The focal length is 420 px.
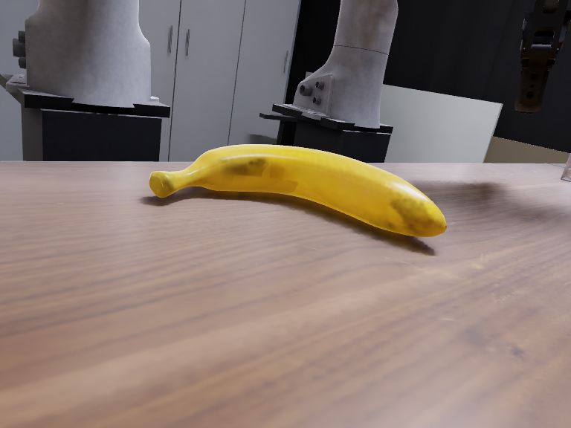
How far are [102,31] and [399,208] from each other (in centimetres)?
42.9

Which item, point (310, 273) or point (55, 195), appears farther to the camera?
point (55, 195)

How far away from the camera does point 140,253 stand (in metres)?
0.18

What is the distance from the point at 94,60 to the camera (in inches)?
19.35

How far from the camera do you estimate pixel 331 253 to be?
21.2cm

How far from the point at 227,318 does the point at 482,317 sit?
0.11 m

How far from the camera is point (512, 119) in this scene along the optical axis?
7.058 feet

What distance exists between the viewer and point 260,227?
23.0cm

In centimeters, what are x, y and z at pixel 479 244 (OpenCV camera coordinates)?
(12.4, 2.0, 26.6)

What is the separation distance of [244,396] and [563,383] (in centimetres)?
10.8

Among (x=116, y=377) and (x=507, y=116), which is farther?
(x=507, y=116)

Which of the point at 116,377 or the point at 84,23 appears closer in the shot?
the point at 116,377

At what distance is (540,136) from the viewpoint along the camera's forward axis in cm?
204.3

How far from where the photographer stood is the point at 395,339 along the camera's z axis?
0.15m

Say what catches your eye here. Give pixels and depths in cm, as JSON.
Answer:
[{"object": "yellow banana", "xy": [305, 167], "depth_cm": 27.2}]

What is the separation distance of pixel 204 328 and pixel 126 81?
470mm

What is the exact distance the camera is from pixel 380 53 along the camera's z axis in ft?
2.59

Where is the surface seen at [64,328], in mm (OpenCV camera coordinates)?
(-66, 34, 125)
